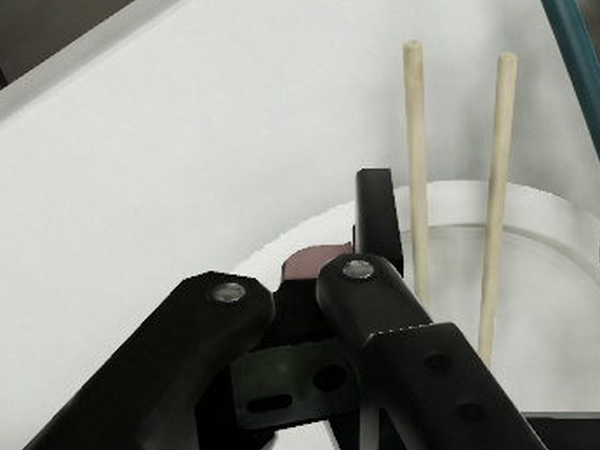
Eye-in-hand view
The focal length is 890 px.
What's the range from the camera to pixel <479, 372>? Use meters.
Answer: roughly 0.097 meters
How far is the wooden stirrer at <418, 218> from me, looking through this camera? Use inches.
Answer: roughly 10.1 inches
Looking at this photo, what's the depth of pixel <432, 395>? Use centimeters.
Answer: roughly 9.4 centimeters
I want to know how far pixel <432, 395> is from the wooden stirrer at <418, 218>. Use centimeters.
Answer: roughly 16.4 centimeters
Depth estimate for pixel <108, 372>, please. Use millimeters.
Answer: roughly 106 millimeters
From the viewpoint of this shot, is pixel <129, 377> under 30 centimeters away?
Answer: yes
